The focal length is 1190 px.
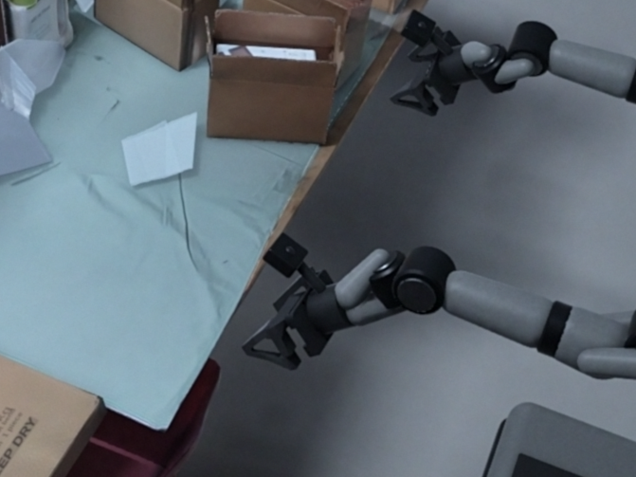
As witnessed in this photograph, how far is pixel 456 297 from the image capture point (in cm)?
136.2

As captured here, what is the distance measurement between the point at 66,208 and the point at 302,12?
54.3cm

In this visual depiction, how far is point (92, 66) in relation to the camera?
7.148 ft

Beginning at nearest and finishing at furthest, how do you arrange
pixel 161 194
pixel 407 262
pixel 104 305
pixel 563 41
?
pixel 407 262 → pixel 563 41 → pixel 104 305 → pixel 161 194

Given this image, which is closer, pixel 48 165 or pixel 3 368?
pixel 3 368

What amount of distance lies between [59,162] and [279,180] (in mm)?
365

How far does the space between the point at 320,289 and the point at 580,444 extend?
91.2 centimetres

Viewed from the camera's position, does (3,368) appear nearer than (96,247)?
Yes

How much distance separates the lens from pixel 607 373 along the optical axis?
130.3cm

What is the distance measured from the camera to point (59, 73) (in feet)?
7.078

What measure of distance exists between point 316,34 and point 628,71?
60.9 cm

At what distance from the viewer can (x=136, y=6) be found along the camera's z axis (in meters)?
2.163

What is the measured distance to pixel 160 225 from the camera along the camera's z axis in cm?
194.9

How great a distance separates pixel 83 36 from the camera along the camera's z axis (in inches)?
87.82

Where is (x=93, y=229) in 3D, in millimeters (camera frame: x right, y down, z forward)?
(-356, -14, 1927)

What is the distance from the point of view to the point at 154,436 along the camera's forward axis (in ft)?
6.038

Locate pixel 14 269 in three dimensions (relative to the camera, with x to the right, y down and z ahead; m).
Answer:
(-0.462, 0.047, 1.859)

